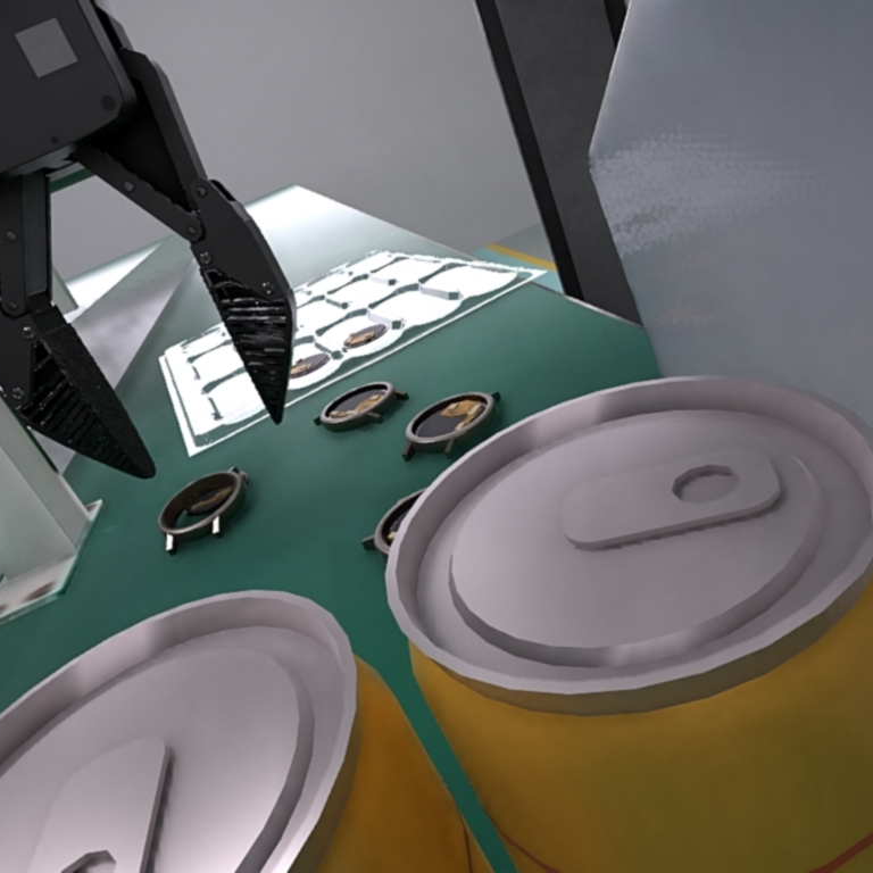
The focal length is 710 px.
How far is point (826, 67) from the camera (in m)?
0.110
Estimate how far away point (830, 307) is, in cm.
13.4
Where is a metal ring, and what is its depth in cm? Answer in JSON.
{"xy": [172, 512], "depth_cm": 35.4}
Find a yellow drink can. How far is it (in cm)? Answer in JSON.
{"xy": [733, 584], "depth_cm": 6.5}
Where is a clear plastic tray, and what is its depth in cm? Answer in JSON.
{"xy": [439, 287], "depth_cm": 55.3}
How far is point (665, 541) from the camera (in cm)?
7.4
